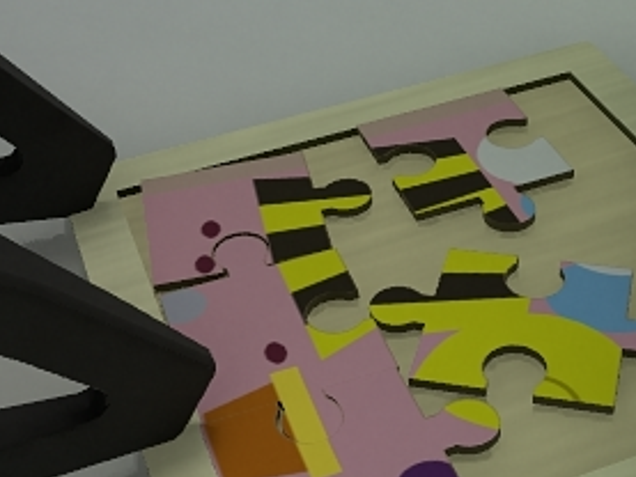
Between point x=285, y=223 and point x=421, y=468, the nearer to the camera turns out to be point x=421, y=468.
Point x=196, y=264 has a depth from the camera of 7.9 in.
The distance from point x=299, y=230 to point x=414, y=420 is 1.9 in.
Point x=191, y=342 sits 6.5 in from the camera.
